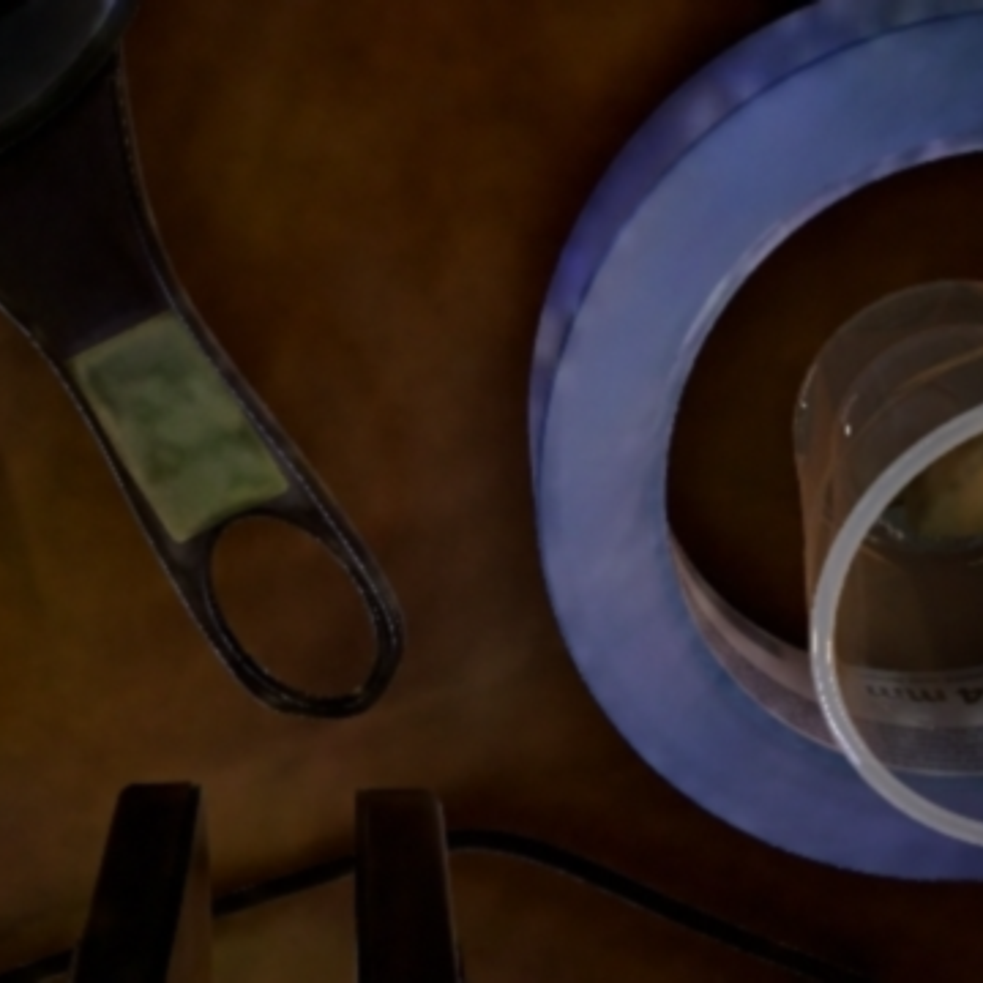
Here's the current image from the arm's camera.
1. Alignment to the black cable @ (675, 907), two components please: lateral and vertical.
right: 1.9 inches, down: 2.4 inches
2. Alignment to the surface at (935, 189), two components please: lateral and vertical.
right: 3.0 inches, up: 1.5 inches
3. Alignment to the surface at (498, 976), two components please: lateral and vertical.
right: 1.0 inches, down: 3.1 inches
4. how far ahead along the gripper direction is the black cable @ (675, 907)
3.6 inches
5. Which side would I find the small clear cup @ (981, 670) on relative to my fingers, left or right?
right
6. Forward distance along the approach axis, fingertips to the small clear cup @ (981, 670)?
2.5 inches
7. Left/right offset of the surface at (203, 684) with respect to the end effector?
left: 0.6 inches
